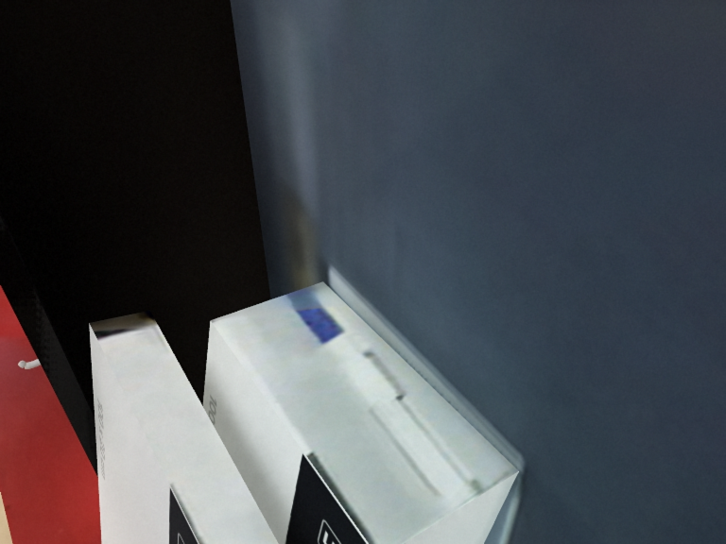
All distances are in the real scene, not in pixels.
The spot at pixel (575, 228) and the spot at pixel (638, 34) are 0.077 meters apart.
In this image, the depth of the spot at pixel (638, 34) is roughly 0.199 meters.
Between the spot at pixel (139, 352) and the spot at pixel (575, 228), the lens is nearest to the spot at pixel (575, 228).
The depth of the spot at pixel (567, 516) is 0.332 meters.
